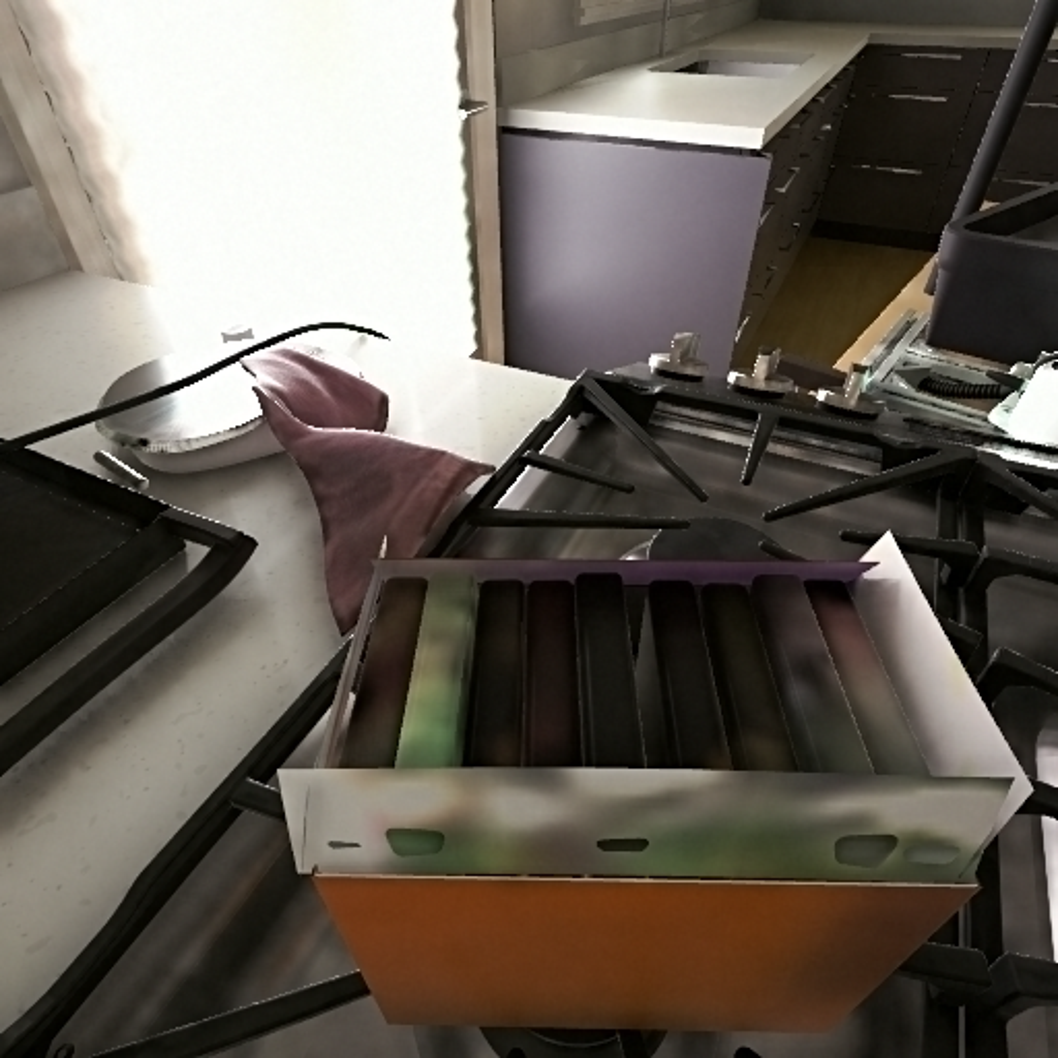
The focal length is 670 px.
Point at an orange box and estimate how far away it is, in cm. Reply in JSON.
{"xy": [523, 974], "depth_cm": 17.3}
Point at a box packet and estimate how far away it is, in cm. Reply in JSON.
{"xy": [780, 608], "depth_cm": 17.3}
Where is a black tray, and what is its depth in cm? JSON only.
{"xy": [94, 521], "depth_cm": 43.3}
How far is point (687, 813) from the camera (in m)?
0.12
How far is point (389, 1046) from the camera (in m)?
0.26
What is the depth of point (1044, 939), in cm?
29.0
